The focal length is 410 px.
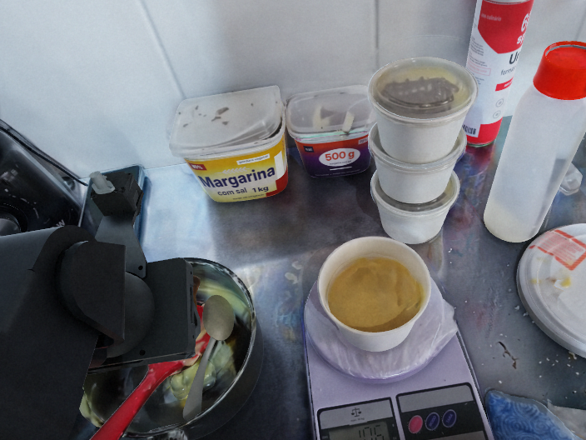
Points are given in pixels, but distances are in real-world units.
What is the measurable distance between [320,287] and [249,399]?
5.83 inches

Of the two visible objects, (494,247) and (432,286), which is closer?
(432,286)

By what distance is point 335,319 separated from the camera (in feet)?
1.16

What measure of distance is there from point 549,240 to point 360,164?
0.26 m

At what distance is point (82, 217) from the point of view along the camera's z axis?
615 millimetres

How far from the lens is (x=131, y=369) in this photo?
1.519 feet

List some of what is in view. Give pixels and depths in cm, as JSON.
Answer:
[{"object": "white cup", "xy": [361, 292], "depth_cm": 40.1}, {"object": "translucent plastic bottle", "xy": [528, 164], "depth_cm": 39.4}, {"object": "margarine tub lid", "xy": [204, 116], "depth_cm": 56.0}]

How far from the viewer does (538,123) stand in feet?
1.19

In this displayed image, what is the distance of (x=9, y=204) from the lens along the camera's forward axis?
53.3 cm

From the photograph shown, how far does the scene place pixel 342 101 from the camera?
22.16 inches

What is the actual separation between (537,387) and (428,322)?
118 mm

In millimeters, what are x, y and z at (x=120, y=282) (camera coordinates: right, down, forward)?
(-94, 34, 235)

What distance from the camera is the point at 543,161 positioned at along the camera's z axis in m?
0.38

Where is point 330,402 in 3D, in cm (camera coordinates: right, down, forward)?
(3.7, 17.3, 38.7)

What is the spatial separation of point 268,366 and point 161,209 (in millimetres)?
300

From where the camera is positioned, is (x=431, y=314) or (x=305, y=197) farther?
(x=305, y=197)

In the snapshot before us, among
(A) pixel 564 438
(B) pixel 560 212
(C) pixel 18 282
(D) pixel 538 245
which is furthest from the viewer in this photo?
(B) pixel 560 212

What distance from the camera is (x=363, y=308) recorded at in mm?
390
